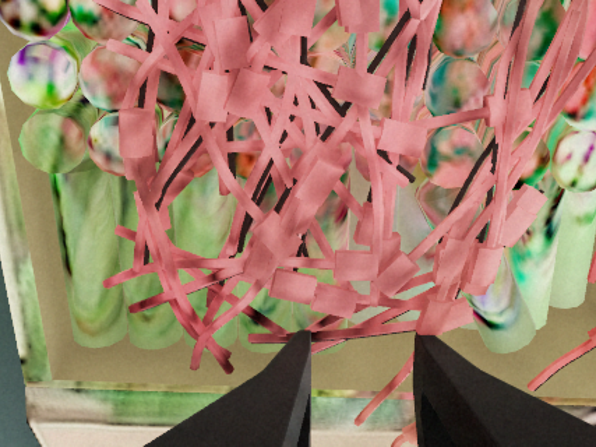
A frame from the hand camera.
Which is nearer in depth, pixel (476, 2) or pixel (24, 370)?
pixel (476, 2)

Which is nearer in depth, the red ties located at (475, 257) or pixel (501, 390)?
pixel (501, 390)

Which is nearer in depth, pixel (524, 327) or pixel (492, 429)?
pixel (492, 429)

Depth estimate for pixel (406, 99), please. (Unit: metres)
0.154 m

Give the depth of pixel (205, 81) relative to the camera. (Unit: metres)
0.148 m

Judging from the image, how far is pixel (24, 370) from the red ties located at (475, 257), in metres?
0.113 m

